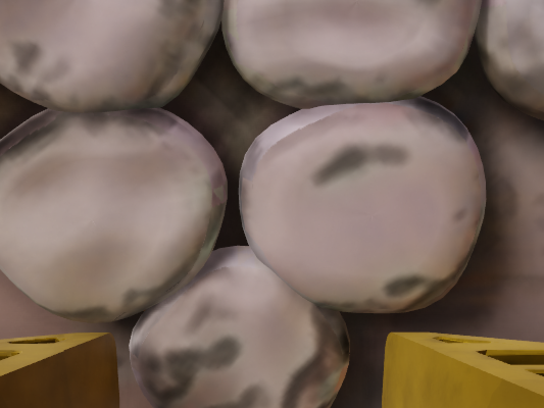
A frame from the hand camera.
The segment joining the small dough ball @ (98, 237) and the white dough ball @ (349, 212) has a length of 3.3 centimetres.
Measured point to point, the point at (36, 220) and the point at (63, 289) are 1.0 centimetres apart.
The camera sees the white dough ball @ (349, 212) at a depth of 8.7 centimetres.
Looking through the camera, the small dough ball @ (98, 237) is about 8.7 centimetres away.
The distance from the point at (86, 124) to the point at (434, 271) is 5.0 centimetres.
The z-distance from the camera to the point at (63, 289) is 8.9 centimetres.
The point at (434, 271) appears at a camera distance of 8.9 centimetres.
